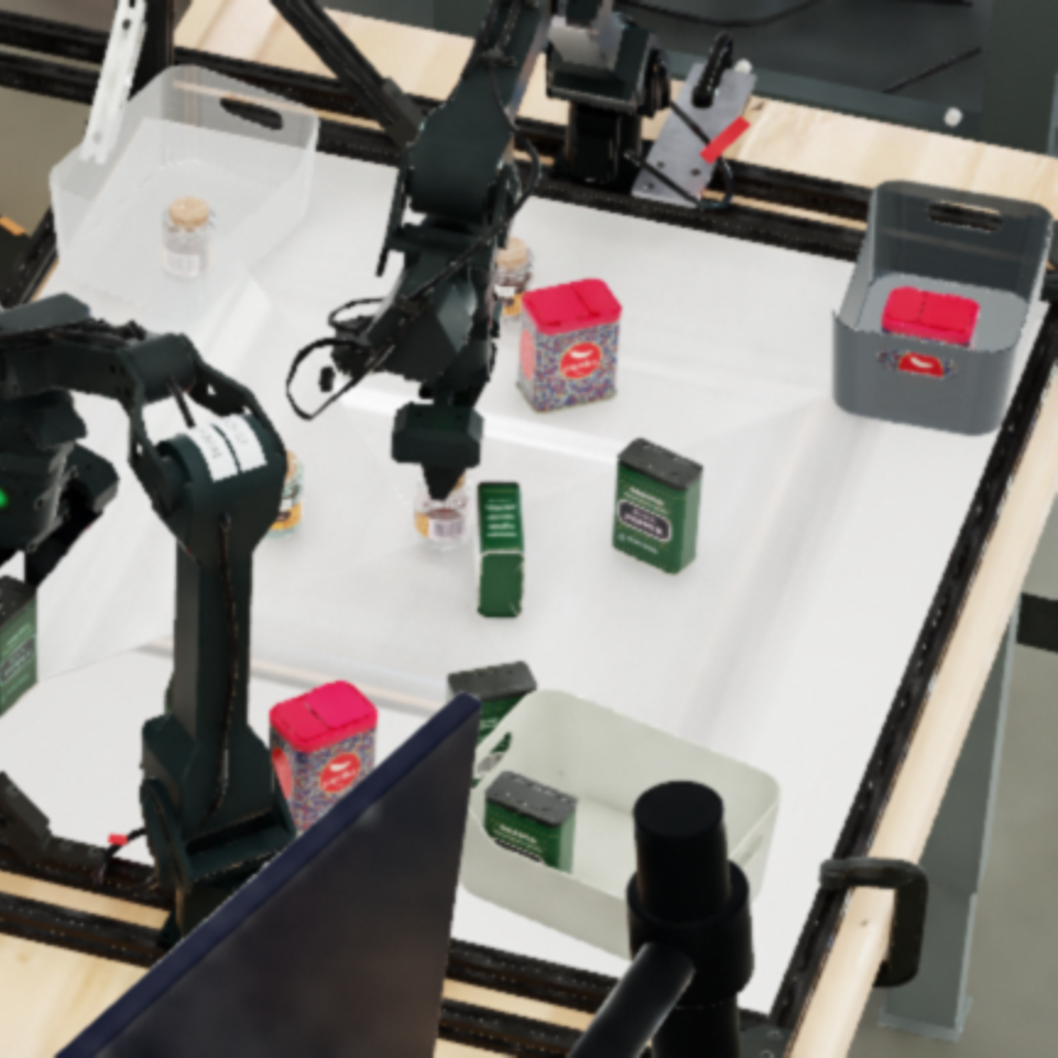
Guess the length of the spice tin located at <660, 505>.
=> About 0.09 meters.
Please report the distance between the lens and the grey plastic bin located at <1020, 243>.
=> It's roughly 4.77 meters from the lens.
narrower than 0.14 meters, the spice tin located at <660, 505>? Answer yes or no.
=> yes
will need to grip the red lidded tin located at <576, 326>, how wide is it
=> I'd put it at 0.07 meters.
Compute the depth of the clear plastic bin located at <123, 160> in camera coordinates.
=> Depth: 4.85 meters.
